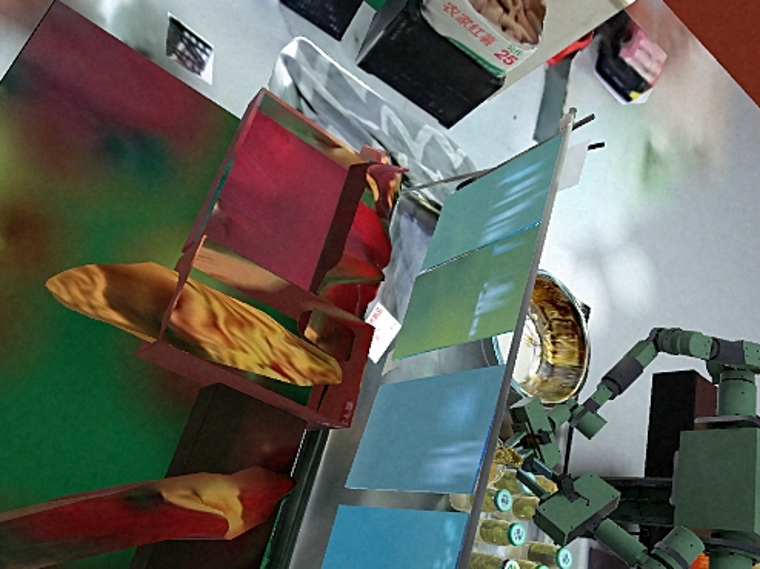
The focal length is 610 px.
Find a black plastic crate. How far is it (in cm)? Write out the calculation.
Pixel: (436, 80)
Edge pixels: (385, 1), (472, 110)
Size in the image = sqrt((472 - 385)**2 + (110 - 1)**2) = 139 px
Actual size ~ 60.3 cm
Distance = focal length * actual size / size in the image = 610 * 60.3 / 139 = 264.6 cm
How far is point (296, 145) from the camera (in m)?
1.51
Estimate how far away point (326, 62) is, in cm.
194.3
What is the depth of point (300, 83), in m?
1.86
